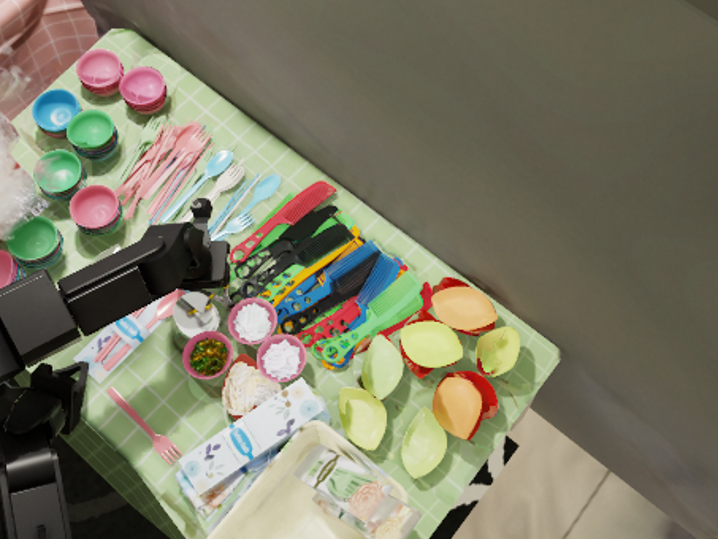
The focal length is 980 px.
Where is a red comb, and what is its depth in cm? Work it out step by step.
Pixel: (309, 198)
Edges: (231, 262), (327, 183)
Apparent size = √((327 - 231)² + (262 - 183)²) = 124 px
Real size ≈ 21.1 cm
Distance from the camera = focal length · real size / apparent size = 980 · 21.1 / 124 = 166.8 cm
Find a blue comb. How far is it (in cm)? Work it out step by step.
Pixel: (385, 276)
Edges: (351, 331), (392, 260)
Apparent size = √((392 - 351)² + (331 - 260)²) = 82 px
Real size ≈ 13.7 cm
Distance from the camera = focal length · real size / apparent size = 980 · 13.7 / 82 = 163.7 cm
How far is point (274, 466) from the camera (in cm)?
140.8
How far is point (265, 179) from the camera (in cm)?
172.5
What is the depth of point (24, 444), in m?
1.356
